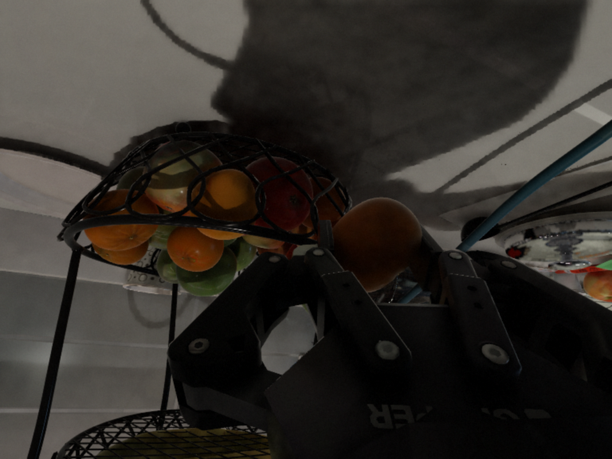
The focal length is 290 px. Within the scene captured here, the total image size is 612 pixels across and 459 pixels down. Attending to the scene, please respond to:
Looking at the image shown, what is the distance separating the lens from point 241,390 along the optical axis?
0.074 metres

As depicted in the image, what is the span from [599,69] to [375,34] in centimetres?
14.1

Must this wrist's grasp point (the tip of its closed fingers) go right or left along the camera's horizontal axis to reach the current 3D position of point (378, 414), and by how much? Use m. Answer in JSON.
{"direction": "left", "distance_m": 0.020}

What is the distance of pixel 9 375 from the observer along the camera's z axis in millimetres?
454

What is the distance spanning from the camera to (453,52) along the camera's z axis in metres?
0.175

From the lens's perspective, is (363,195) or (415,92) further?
(363,195)

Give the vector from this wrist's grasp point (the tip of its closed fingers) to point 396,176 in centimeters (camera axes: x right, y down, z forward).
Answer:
(6.1, -6.0, 13.9)

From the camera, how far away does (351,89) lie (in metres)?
0.207

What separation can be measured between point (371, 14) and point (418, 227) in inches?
4.73

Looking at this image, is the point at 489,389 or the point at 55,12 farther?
the point at 55,12

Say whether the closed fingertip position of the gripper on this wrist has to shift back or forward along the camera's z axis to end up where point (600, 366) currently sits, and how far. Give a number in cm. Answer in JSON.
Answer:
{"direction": "back", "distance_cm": 9.3}

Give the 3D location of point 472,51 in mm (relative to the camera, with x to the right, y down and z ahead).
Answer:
(100, -107, 174)

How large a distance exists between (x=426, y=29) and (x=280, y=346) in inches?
23.20

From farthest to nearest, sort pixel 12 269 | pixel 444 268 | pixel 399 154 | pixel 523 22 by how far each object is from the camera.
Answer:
pixel 12 269
pixel 399 154
pixel 523 22
pixel 444 268

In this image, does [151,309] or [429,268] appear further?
[151,309]

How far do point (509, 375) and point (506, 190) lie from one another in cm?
31.7

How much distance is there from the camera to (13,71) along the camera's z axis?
0.216m

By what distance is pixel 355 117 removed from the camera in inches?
9.15

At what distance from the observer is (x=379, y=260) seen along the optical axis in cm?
12.9

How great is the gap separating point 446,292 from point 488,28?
0.156 meters

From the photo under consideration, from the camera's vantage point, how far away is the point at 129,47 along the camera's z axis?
0.190 meters

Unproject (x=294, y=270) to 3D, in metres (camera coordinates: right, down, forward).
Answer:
(-0.005, 0.017, 0.120)

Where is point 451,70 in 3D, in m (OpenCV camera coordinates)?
(0.094, -0.103, 0.187)

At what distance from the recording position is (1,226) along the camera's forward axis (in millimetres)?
494

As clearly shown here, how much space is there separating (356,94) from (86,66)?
195 mm

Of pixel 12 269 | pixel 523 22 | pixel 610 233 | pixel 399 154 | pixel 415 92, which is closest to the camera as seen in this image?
pixel 523 22

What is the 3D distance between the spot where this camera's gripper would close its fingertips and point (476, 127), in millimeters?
146
